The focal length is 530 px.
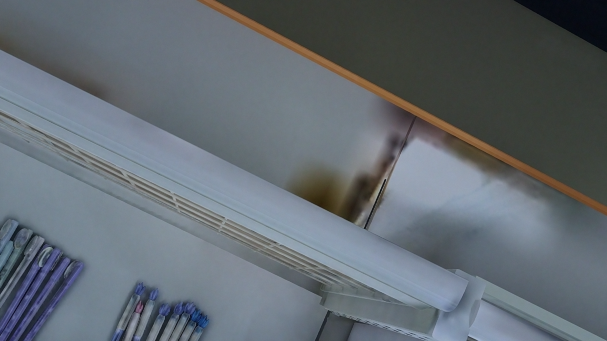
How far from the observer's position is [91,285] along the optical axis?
73.8 cm

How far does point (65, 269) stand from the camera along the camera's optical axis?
73.5 centimetres

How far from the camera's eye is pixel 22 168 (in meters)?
0.748

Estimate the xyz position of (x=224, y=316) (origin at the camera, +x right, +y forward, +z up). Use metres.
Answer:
(-0.113, 0.764, -0.209)

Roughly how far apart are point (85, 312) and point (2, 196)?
19.7 cm

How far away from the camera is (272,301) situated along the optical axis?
781mm

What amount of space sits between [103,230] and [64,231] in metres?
0.051

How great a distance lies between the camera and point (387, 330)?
2.183 feet

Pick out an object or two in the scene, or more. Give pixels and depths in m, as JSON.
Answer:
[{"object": "pale grey pen", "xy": [36, 242], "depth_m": 0.724}, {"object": "light blue pen", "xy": [5, 232], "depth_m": 0.713}, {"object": "purple pen", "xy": [71, 269], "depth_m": 0.731}]

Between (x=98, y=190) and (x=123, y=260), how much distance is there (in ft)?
0.350

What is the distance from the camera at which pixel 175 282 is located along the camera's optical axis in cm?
76.0

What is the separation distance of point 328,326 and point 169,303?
0.768ft

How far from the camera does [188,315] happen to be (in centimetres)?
74.5

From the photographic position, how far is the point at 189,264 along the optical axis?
0.768 m

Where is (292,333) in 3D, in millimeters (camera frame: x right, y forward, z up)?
(-16, 778, -238)
